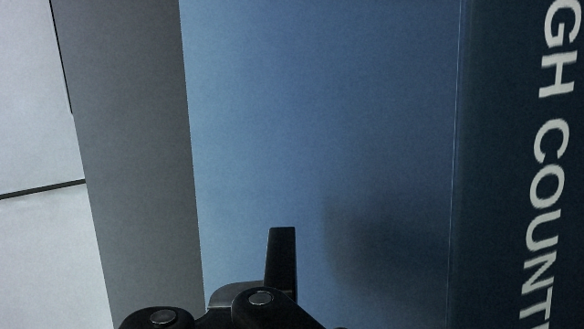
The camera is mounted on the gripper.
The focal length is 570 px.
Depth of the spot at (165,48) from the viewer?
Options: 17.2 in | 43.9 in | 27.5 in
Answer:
17.2 in
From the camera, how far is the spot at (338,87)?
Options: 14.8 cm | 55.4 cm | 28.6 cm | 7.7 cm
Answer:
14.8 cm
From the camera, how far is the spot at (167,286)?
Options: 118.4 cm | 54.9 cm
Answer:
54.9 cm
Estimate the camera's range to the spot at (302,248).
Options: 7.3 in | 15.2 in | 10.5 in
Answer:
7.3 in
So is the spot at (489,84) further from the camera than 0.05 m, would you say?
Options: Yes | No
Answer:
Yes
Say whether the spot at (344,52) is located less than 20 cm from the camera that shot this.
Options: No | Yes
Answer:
Yes
